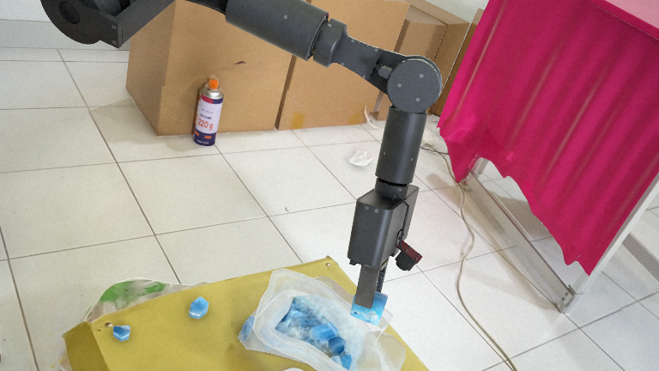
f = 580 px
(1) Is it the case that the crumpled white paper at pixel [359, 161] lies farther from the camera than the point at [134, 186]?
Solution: Yes.
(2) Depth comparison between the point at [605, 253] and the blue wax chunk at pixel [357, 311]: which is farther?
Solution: The point at [605, 253], it's more distant.
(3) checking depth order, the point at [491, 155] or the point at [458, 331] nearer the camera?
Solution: The point at [458, 331], it seems.
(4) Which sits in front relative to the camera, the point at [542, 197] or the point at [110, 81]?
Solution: The point at [542, 197], I think.
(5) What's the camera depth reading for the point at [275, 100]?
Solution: 1.84 m.
